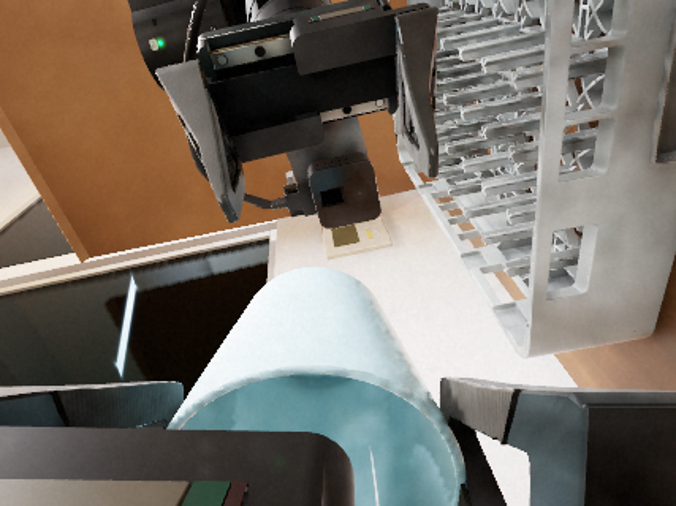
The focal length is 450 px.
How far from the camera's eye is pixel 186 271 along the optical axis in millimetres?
1017

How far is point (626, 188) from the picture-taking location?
277mm

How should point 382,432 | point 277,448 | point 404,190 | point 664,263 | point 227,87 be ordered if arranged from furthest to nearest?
point 404,190, point 664,263, point 227,87, point 382,432, point 277,448

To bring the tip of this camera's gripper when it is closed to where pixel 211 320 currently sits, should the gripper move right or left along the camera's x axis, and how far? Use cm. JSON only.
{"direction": "left", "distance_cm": 22.7}

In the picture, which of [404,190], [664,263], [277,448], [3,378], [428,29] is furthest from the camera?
[404,190]

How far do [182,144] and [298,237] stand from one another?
30.1cm

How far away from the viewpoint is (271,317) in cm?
12.6

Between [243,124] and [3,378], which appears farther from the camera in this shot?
[3,378]

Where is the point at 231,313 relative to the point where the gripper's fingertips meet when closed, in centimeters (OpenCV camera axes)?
(-19.1, 6.7, 71.1)

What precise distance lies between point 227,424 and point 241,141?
16.2 centimetres

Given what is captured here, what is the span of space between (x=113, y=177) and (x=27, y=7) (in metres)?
0.317

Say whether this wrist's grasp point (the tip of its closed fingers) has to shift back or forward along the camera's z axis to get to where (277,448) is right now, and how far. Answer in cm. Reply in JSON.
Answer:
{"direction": "back", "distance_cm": 8.0}

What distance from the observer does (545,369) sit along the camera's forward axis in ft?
1.740

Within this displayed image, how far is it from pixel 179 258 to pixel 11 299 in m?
0.390

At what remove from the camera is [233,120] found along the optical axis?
0.826ft

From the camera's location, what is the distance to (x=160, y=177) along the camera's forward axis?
956 millimetres

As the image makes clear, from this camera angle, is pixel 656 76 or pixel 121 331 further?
pixel 121 331

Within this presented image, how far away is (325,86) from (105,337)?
2.578 feet

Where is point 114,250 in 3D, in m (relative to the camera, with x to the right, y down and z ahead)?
(-0.505, -0.005, 1.034)

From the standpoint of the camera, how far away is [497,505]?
101 mm

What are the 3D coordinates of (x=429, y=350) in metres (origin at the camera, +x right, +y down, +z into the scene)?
(0.121, 0.129, 0.593)

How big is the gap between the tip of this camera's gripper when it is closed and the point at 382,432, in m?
0.036

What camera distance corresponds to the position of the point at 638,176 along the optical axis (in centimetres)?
27.3

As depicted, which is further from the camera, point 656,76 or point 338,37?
point 656,76

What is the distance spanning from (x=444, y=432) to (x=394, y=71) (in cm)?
20.0

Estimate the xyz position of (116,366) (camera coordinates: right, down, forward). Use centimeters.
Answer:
(-37.6, 19.2, 77.5)

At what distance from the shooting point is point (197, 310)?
873 millimetres
